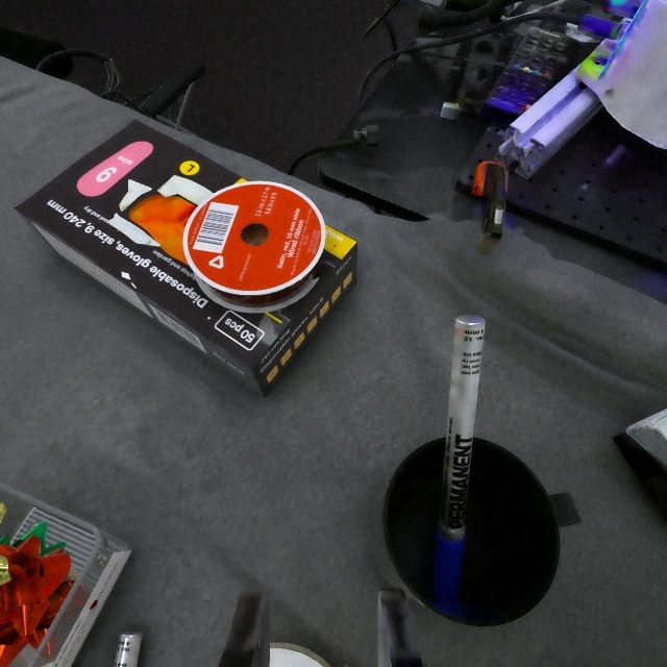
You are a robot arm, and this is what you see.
Determine the vertical component, in the gripper camera image, of the black glove box seen at (134, 247)'s offset from the gripper's pointing line.
11.8 cm up

Left or right of the claw is the point at (56, 334)?
left

To get the tool pointing straight at the permanent marker seen at (469, 338), which way do I go and by how much?
6.2 cm right, 6.4 cm up

